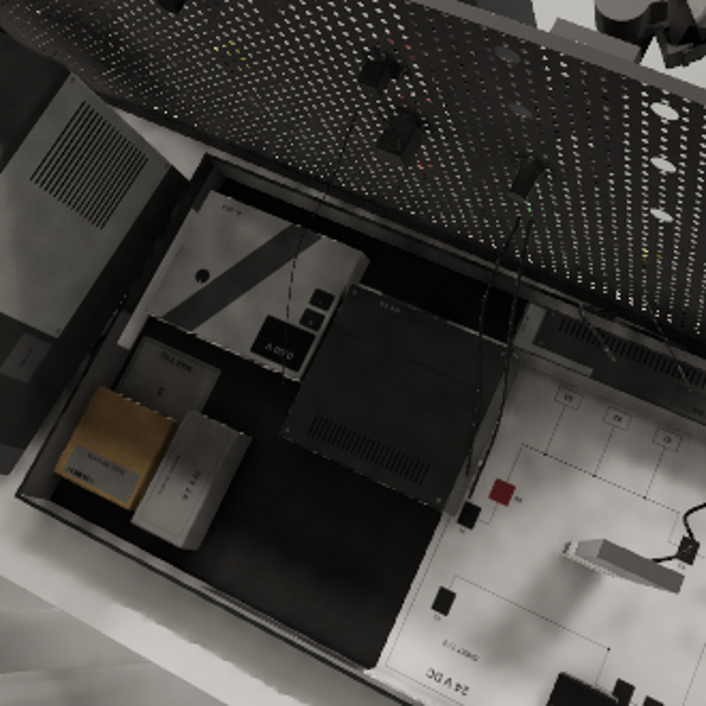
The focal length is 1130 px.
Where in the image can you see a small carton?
[116, 452]

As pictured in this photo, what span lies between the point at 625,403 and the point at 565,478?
10.8 centimetres

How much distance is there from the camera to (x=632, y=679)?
1226mm

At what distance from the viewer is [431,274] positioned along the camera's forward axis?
1378 mm

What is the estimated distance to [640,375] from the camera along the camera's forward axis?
1.197 meters

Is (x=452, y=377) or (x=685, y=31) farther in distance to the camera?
(x=452, y=377)

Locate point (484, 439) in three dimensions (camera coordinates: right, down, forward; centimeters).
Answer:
(14.9, 9.6, 129.1)

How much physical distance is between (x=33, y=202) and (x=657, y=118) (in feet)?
2.298

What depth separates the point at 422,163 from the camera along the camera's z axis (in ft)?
3.866

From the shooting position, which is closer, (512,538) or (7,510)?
(512,538)

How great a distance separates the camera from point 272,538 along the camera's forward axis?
1358mm

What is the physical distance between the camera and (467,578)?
1.292 meters

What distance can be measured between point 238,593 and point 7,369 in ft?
1.195

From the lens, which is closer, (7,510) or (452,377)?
(452,377)

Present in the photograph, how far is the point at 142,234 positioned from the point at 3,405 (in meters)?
0.255

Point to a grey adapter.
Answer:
[217, 458]

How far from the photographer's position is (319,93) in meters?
1.118

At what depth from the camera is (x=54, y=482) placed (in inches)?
56.42

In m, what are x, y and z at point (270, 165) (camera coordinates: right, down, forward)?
(-0.107, -0.243, 1.470)
